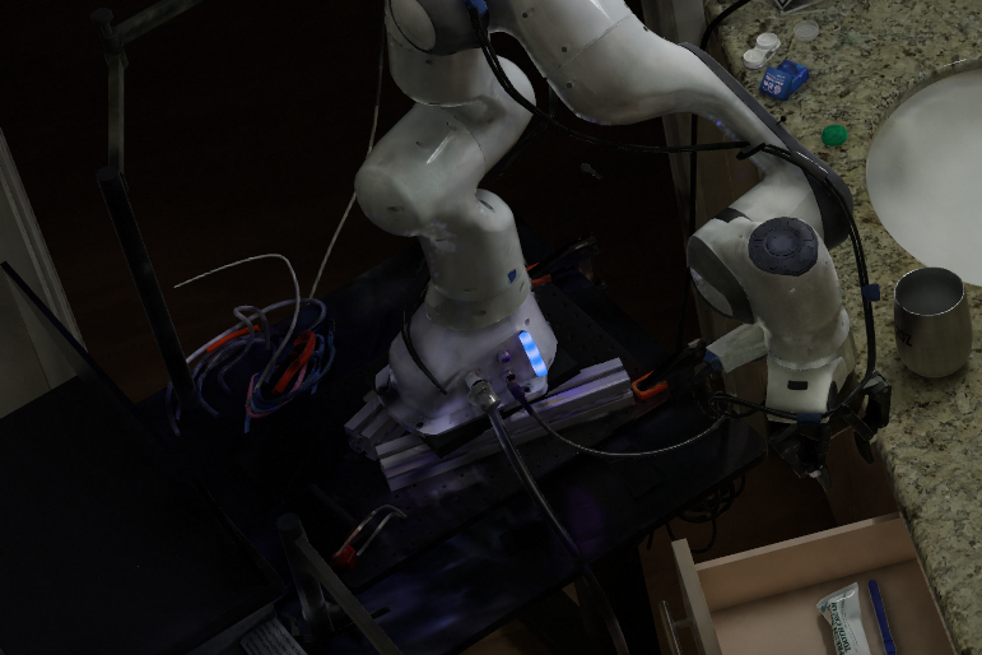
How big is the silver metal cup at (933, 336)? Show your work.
Real size ≈ 12.3 cm
Edge pixels: (933, 266), (933, 376)
Size in pixels = 376 − 266 = 110 px
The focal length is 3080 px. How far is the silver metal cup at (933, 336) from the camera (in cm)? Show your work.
Distance = focal length × real size ÷ size in pixels = 3080 × 12.3 ÷ 110 = 344.4 cm
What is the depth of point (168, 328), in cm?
367.3
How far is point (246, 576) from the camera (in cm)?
337.3
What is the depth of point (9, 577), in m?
3.422
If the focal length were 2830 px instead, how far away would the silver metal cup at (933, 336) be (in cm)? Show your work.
Distance = focal length × real size ÷ size in pixels = 2830 × 12.3 ÷ 110 = 316.4 cm
